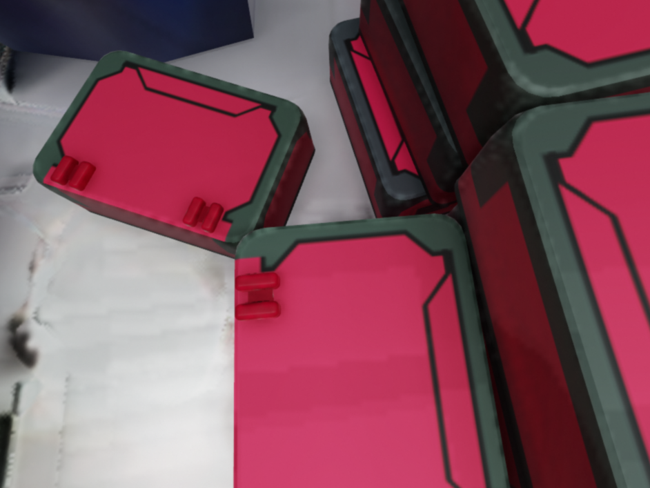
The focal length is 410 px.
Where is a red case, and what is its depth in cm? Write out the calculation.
Position in the image: (139, 164)
Edge pixels: (150, 231), (201, 73)
Apparent span = √((201 - 150)² + (231 - 73)²) = 166 px
Actual span ≈ 7.8 cm
Depth = focal length × actual span / apparent span = 410 × 7.8 / 166 = 19.3 cm
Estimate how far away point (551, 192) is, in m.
0.086
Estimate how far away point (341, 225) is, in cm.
12.7
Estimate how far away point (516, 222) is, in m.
0.092
